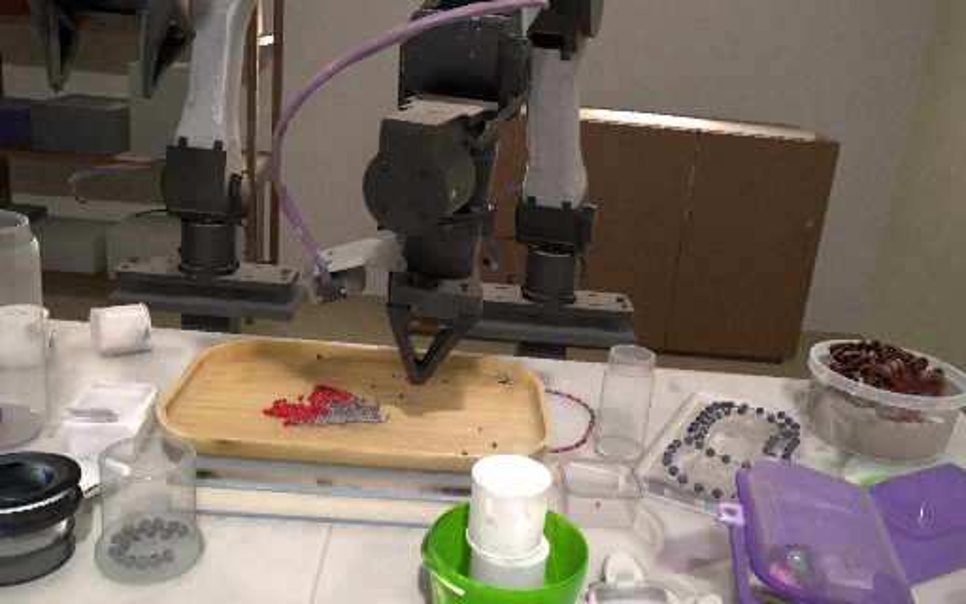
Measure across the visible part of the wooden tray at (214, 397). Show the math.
Actual span ≈ 31.9 cm
Endpoints: (168, 393), (550, 420)
Span in the image = √((550 − 168)² + (420 − 393)²) = 383 px
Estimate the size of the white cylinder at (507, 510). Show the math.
Actual span ≈ 6.4 cm
Endpoints: (503, 560), (513, 455)
Span in the image = √((513 − 503)² + (560 − 455)²) = 105 px
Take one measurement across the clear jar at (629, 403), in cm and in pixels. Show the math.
Actual span ≈ 4.3 cm
Endpoints: (600, 399), (650, 406)
Span in the image = √((650 − 600)² + (406 − 399)²) = 50 px
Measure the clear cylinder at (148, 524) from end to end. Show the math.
Actual span ≈ 9.3 cm
Endpoints: (148, 436), (148, 583)
Span in the image = 583 − 436 = 147 px
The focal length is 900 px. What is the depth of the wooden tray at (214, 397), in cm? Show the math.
Distance from the camera = focal length × actual span / span in the image = 900 × 31.9 / 383 = 75.0 cm
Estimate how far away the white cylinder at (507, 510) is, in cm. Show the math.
Distance from the camera = focal length × actual span / span in the image = 900 × 6.4 / 105 = 54.9 cm
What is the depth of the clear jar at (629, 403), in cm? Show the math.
Distance from the camera = focal length × actual span / span in the image = 900 × 4.3 / 50 = 77.4 cm
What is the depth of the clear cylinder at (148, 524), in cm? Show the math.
Distance from the camera = focal length × actual span / span in the image = 900 × 9.3 / 147 = 56.9 cm
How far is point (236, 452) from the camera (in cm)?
66.7
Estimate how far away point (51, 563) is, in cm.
56.7
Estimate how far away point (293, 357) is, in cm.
85.5
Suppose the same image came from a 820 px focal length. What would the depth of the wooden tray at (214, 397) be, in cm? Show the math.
Distance from the camera = focal length × actual span / span in the image = 820 × 31.9 / 383 = 68.3 cm
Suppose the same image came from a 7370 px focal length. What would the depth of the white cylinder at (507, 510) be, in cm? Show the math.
Distance from the camera = focal length × actual span / span in the image = 7370 × 6.4 / 105 = 449.2 cm
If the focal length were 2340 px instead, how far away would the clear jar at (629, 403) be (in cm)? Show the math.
Distance from the camera = focal length × actual span / span in the image = 2340 × 4.3 / 50 = 201.2 cm
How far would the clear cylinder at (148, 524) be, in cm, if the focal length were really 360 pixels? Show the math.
Distance from the camera = focal length × actual span / span in the image = 360 × 9.3 / 147 = 22.8 cm
